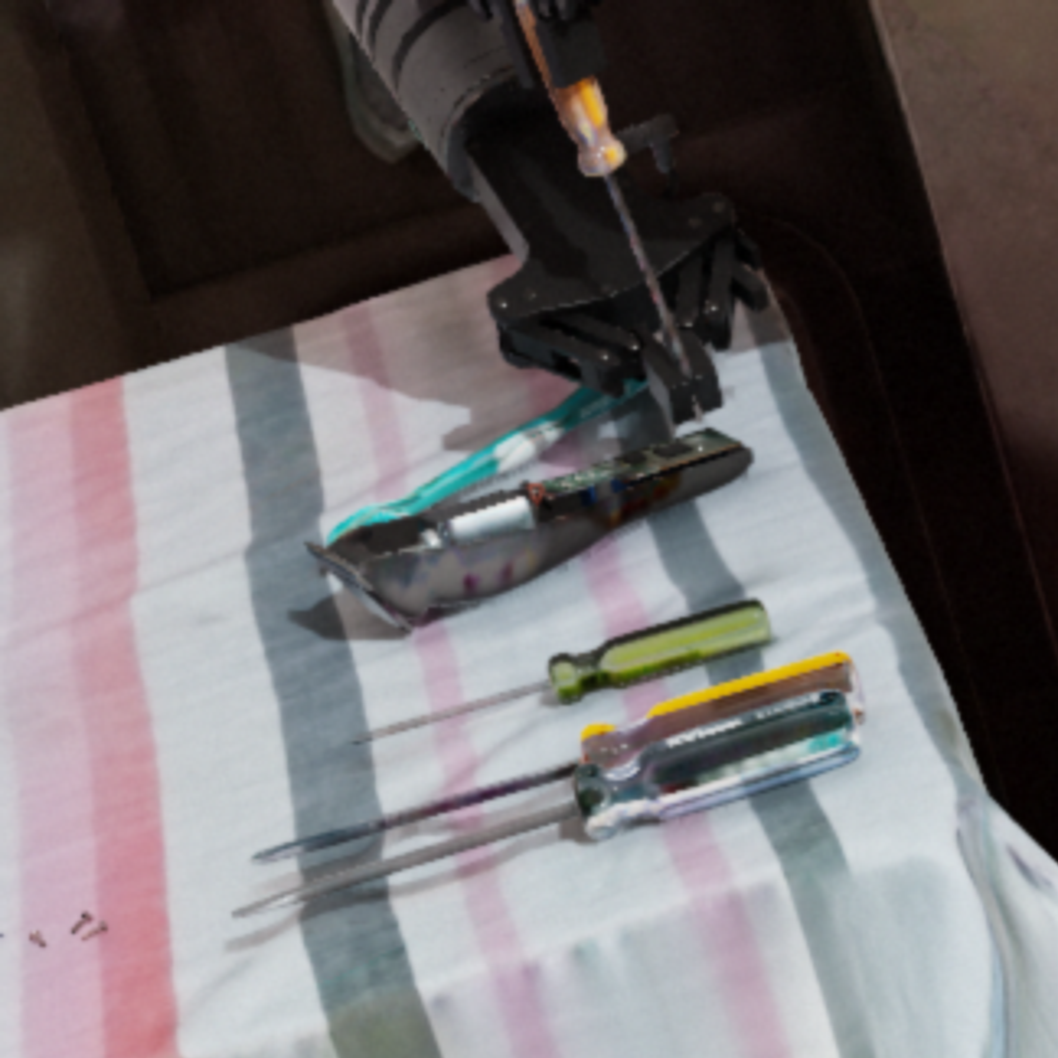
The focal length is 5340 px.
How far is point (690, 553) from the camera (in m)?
1.69
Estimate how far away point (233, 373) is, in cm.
197.9
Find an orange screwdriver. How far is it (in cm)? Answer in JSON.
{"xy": [569, 106], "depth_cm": 168.2}
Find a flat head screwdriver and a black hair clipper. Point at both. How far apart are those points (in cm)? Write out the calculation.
Flat head screwdriver: at (811, 742), depth ≈ 150.1 cm
Black hair clipper: at (524, 530), depth ≈ 169.3 cm
Gap across the image ≈ 11.2 cm
Depth gap = 169.3 - 150.1 = 19.2 cm
Total distance = √(gap across the image² + depth gap²) = √(11.2² + 19.2²) = 22.2 cm
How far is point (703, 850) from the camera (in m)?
1.49
